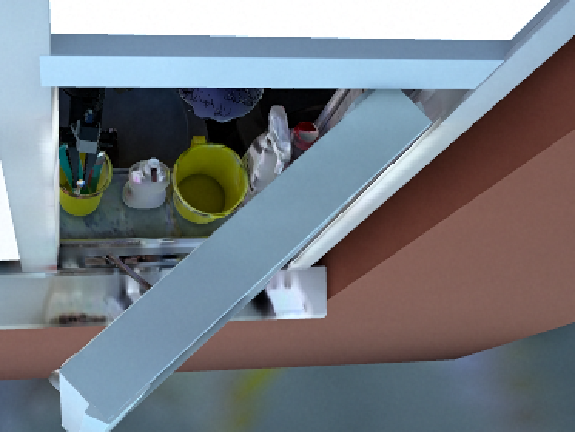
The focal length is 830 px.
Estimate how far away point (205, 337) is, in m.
1.54
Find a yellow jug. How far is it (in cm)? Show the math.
Position in the image: (196, 198)
Edges: (190, 220), (226, 146)
Span in pixels = √((226 - 190)² + (220 - 146)²) = 82 px
Real span ≈ 16.3 cm
Distance = focal length × real span / span in pixels = 830 × 16.3 / 82 = 165.0 cm
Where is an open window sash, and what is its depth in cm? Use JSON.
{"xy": [193, 301], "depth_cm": 81.1}
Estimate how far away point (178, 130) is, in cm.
197.9
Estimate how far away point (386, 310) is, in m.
1.85
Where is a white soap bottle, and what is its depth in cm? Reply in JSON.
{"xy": [136, 185], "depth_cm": 156.1}
